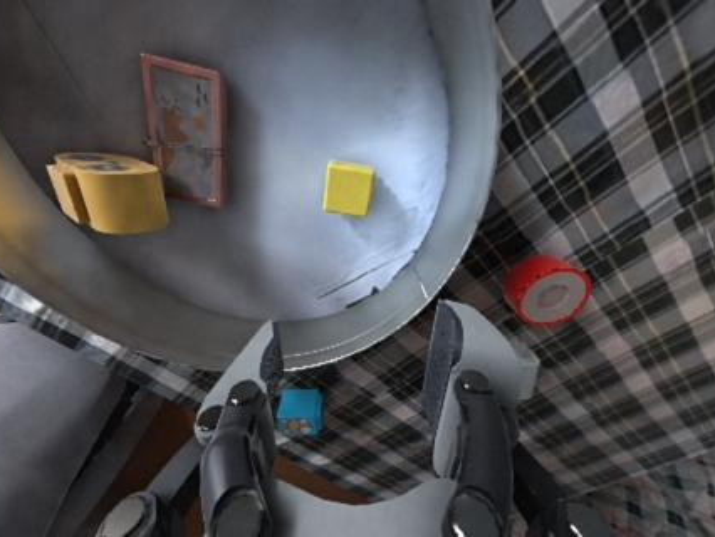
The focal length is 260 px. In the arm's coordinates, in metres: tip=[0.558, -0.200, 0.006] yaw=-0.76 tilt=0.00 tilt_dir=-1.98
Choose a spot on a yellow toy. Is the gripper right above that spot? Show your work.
Yellow toy: at (103, 193)
Spot straight below the gripper: (355, 257)
Gap right in the image ≈ -0.124 m
Gap up in the image ≈ 0.058 m
Image right, in the arm's axes = (cos(yaw), sin(yaw)) = (cos(-0.76), sin(-0.76)) = (0.725, -0.689)
Image up, in the arm's axes = (-sin(yaw), cos(yaw)) = (0.689, 0.725)
Move = gap right * image right + gap up * image up = -0.124 * (0.725, -0.689) + 0.058 * (0.689, 0.725) = (-0.050, 0.127) m
Goal = tip + move = (0.558, -0.200) + (-0.050, 0.127) = (0.508, -0.073) m
Length of the move = sqrt((-0.050)^2 + 0.127^2) = 0.136 m
Lined up (within 0.02 m)? 0.136 >= 0.02, so no
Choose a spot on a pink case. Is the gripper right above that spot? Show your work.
Pink case: at (173, 86)
Spot straight below the gripper: (355, 257)
Gap right in the image ≈ -0.096 m
Gap up in the image ≈ 0.107 m
Image right, in the arm's axes = (cos(yaw), sin(yaw)) = (cos(-0.76), sin(-0.76)) = (0.725, -0.689)
Image up, in the arm's axes = (-sin(yaw), cos(yaw)) = (0.689, 0.725)
Move = gap right * image right + gap up * image up = -0.096 * (0.725, -0.689) + 0.107 * (0.689, 0.725) = (0.004, 0.144) m
Goal = tip + move = (0.558, -0.200) + (0.004, 0.144) = (0.562, -0.056) m
Length of the move = sqrt(0.004^2 + 0.144^2) = 0.144 m
Lined up (within 0.02 m)? 0.144 >= 0.02, so no
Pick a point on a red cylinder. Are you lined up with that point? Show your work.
Red cylinder: at (541, 279)
Spot straight below the gripper: (355, 257)
Gap right in the image ≈ 0.135 m
Gap up in the image ≈ -0.010 m
Image right, in the arm's axes = (cos(yaw), sin(yaw)) = (cos(-0.76), sin(-0.76)) = (0.725, -0.689)
Image up, in the arm's axes = (-sin(yaw), cos(yaw)) = (0.689, 0.725)
Move = gap right * image right + gap up * image up = 0.135 * (0.725, -0.689) + (-0.010) * (0.689, 0.725) = (0.091, -0.100) m
Goal = tip + move = (0.558, -0.200) + (0.091, -0.100) = (0.649, -0.300) m
Length of the move = sqrt(0.091^2 + (-0.100)^2) = 0.135 m
Lined up (within 0.02 m)? 0.135 >= 0.02, so no
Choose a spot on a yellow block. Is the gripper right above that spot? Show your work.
Yellow block: at (353, 200)
Spot straight below the gripper: (355, 257)
Gap right in the image ≈ 0.000 m
Gap up in the image ≈ 0.050 m
Image right, in the arm's axes = (cos(yaw), sin(yaw)) = (cos(-0.76), sin(-0.76)) = (0.725, -0.689)
Image up, in the arm's axes = (-sin(yaw), cos(yaw)) = (0.689, 0.725)
Move = gap right * image right + gap up * image up = 0.000 * (0.725, -0.689) + 0.050 * (0.689, 0.725) = (0.034, 0.036) m
Goal = tip + move = (0.558, -0.200) + (0.034, 0.036) = (0.592, -0.164) m
Length of the move = sqrt(0.034^2 + 0.036^2) = 0.050 m
Lined up (within 0.02 m)? 0.050 >= 0.02, so no
